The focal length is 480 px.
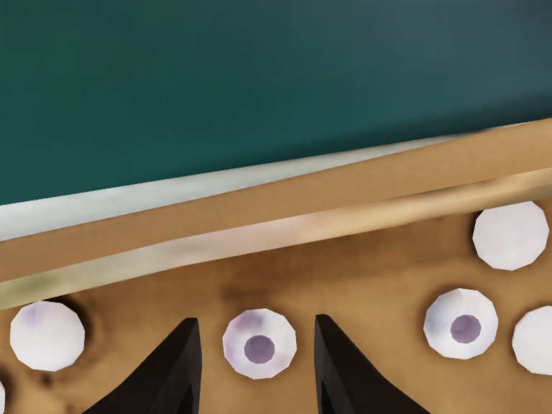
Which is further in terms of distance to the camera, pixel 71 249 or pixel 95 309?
pixel 95 309

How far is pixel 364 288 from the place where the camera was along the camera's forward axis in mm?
127

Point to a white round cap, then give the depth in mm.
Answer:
[271, 333], 120 mm

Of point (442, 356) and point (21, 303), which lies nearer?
point (21, 303)

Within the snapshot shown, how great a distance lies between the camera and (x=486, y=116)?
0.132 m

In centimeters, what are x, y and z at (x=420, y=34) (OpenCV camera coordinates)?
(3.9, -4.6, 12.8)

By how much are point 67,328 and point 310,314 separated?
0.062 m

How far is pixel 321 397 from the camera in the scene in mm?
102

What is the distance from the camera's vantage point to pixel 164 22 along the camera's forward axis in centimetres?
12.6

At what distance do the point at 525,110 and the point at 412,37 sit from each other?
0.123 ft

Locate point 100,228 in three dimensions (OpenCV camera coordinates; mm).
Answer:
(-42, 5, 115)

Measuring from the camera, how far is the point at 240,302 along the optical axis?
0.127 meters

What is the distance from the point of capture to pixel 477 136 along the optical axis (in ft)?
0.411

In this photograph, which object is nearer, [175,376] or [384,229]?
[175,376]

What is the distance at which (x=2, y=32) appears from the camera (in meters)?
0.126

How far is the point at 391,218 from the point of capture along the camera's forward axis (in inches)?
2.91

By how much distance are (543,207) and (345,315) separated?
58 millimetres

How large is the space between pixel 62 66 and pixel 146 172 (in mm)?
35
